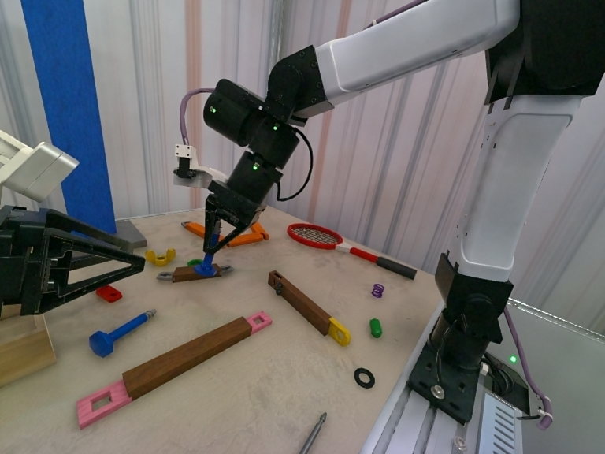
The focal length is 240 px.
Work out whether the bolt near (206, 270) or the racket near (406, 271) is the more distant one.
The racket.

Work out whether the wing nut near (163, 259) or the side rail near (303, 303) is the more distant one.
The wing nut.

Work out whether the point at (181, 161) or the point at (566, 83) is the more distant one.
The point at (181, 161).

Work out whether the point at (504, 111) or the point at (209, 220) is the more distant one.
The point at (209, 220).

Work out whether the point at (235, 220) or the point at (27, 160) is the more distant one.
The point at (235, 220).

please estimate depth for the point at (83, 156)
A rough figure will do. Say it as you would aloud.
Seventeen inches.

